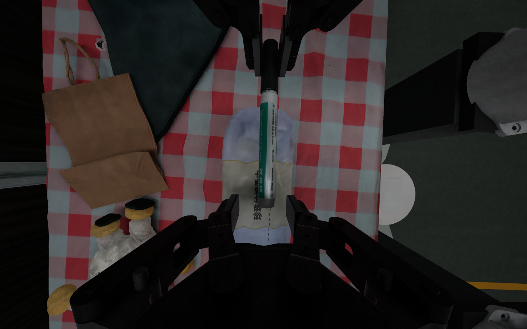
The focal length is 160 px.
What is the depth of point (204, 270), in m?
0.066
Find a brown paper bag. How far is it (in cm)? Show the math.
Pixel: (117, 121)
Edges: (55, 130), (141, 105)
Apparent size = sqrt((141 - 55)^2 + (130 - 105)^2) = 90 px
True size: about 15.3 cm
Depth = focal length * true size / apparent size = 160 * 15.3 / 90 = 27.2 cm
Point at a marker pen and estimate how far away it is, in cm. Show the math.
Pixel: (267, 113)
Edges: (266, 208), (269, 89)
Apparent size = sqrt((269 - 266)^2 + (208 - 89)^2) = 119 px
True size: about 10.2 cm
Depth = focal length * true size / apparent size = 160 * 10.2 / 119 = 13.7 cm
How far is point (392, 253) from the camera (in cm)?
7.7
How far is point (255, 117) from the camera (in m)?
0.187
